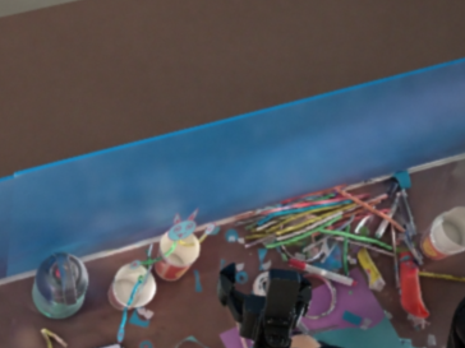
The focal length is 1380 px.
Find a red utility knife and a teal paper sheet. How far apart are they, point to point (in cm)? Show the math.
Red utility knife: pixel (410, 296), depth ≈ 252.3 cm
Teal paper sheet: pixel (383, 346), depth ≈ 251.7 cm
Difference across the image ≈ 10.4 cm
Depth difference = 252.3 − 251.7 = 0.6 cm
Straight-line distance = √(difference across the image² + depth difference²) = √(10.4² + 0.6²) = 10.4 cm
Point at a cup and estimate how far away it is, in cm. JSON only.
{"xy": [173, 258], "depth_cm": 251.5}
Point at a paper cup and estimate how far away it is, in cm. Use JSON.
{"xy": [451, 240], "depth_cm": 252.3}
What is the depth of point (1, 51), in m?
2.592
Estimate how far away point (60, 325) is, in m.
2.475
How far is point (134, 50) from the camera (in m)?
2.616
